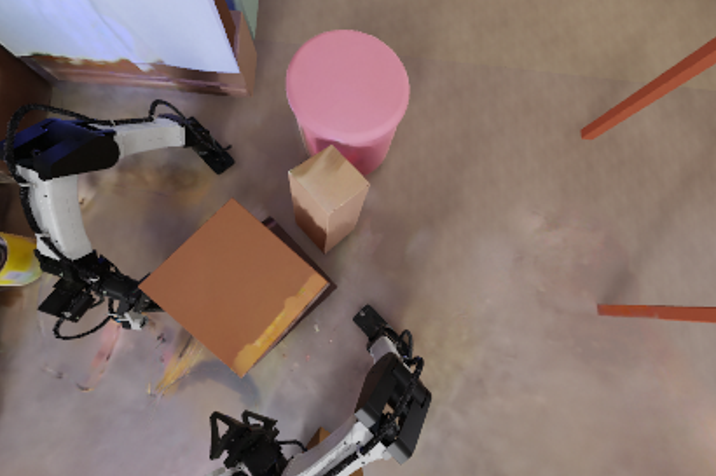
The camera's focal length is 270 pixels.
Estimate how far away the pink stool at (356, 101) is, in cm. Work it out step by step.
True size ≈ 29.0 cm
Edges: (286, 78), (401, 117)
Size in the image = √((401 − 286)² + (117 − 78)²) = 121 px
Depth = focal length × true size ÷ size in the image = 270 × 29.0 ÷ 121 = 64.7 cm
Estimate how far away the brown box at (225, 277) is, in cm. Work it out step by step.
True size ≈ 29.4 cm
Edges: (185, 241), (286, 331)
Size in the image = √((286 − 185)² + (331 − 241)²) = 135 px
Depth = focal length × true size ÷ size in the image = 270 × 29.4 ÷ 135 = 58.8 cm
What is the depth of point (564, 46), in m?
1.057
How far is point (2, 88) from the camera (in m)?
0.685
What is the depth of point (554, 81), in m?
1.029
